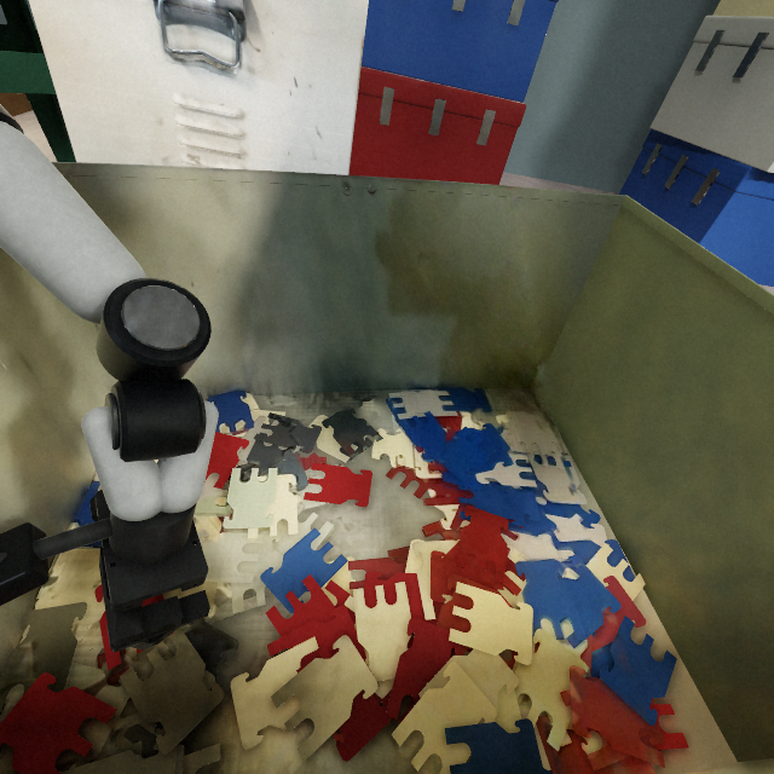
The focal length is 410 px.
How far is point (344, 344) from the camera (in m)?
0.595
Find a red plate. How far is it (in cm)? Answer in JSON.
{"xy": [614, 726], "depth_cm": 36.9}
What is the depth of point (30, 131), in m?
1.472
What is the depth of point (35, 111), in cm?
97.6
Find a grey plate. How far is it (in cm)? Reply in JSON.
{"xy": [55, 648], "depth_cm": 37.2}
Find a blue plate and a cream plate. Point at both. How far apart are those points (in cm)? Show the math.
Blue plate: pixel (634, 662), depth ≈ 40.9 cm
Cream plate: pixel (498, 627), depth ≈ 41.0 cm
Difference in the image plane ≈ 13.8 cm
Depth difference = 41.0 − 40.9 = 0.1 cm
Straight-line distance = √(difference in the image plane² + depth difference²) = √(13.8² + 0.1²) = 13.8 cm
